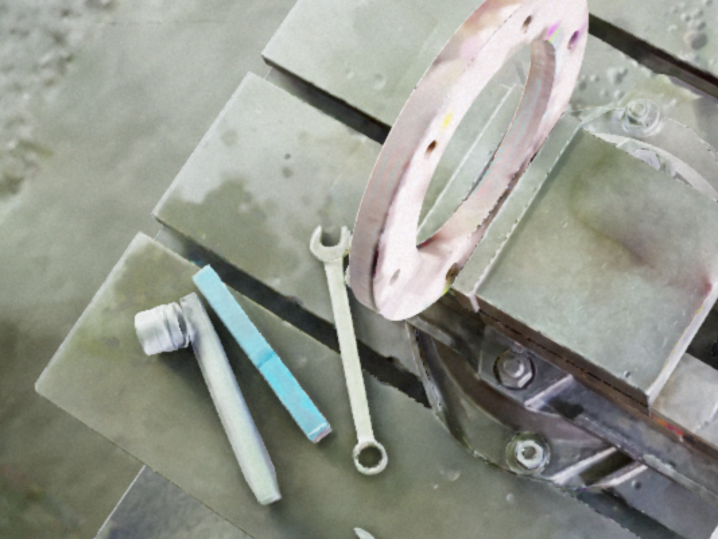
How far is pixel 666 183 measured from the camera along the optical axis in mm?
1199

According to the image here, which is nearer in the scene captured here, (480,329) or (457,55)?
(457,55)

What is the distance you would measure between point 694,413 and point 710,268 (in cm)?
10.7

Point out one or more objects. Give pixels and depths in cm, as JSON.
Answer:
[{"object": "long blue bar", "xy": [225, 303], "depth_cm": 138.1}, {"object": "pale silver combination wrench", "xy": [352, 368], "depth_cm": 136.0}, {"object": "pinkish flange ring", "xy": [419, 146], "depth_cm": 101.9}, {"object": "bolt", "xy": [654, 119], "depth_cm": 135.9}, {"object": "silver metal cylinder", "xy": [162, 320], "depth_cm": 137.2}, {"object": "silver socket wrench", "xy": [206, 342], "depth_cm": 137.6}]

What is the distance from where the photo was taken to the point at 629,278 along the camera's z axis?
1183 mm

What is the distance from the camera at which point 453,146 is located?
1.239 metres

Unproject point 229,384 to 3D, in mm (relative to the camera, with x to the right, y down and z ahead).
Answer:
(-108, 96, 1361)

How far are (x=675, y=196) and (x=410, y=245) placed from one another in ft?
0.727

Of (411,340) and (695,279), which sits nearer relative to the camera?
(695,279)

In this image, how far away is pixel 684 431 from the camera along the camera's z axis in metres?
1.212

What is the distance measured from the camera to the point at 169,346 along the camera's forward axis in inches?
54.31

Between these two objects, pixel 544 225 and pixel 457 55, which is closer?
pixel 457 55

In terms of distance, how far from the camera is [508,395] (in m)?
1.271

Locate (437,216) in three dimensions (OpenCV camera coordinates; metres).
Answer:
(0.059, -0.040, 1.224)

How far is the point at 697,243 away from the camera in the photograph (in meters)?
1.181

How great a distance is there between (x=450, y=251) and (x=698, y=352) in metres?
0.223

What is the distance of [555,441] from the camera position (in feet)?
4.237

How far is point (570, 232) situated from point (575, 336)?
7.9 centimetres
